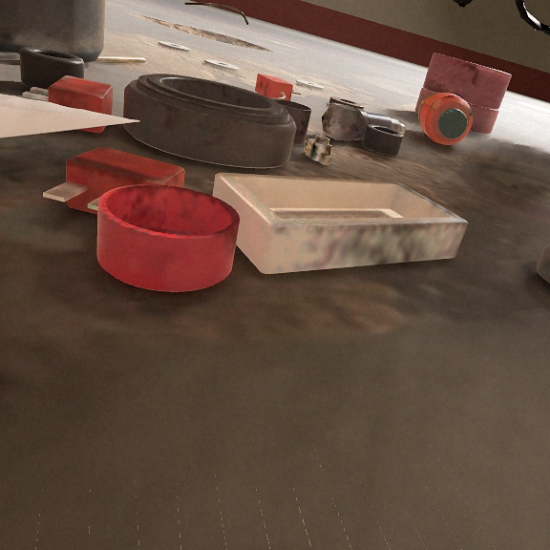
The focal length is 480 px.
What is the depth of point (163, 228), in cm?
9.4
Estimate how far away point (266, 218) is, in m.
0.09
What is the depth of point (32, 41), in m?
0.20
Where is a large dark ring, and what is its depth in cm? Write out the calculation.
Position in the image: (207, 105)
Endpoints: (124, 104), (293, 138)
Size in pixels = sqrt((293 - 124)^2 + (138 - 104)^2) = 172 px
Physical size ≈ 5.2 cm
Distance from the camera = focal length * physical size / size in pixels = 480 * 5.2 / 172 = 14.5 cm
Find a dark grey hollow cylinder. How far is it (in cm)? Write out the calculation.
Position in the image: (382, 140)
Endpoints: (363, 134), (401, 145)
Size in pixels = sqrt((401 - 363)^2 + (145 - 134)^2) = 40 px
Physical size ≈ 1.8 cm
Distance from the camera = focal length * physical size / size in pixels = 480 * 1.8 / 40 = 21.6 cm
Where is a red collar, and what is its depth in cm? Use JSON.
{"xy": [130, 238], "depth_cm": 7.3}
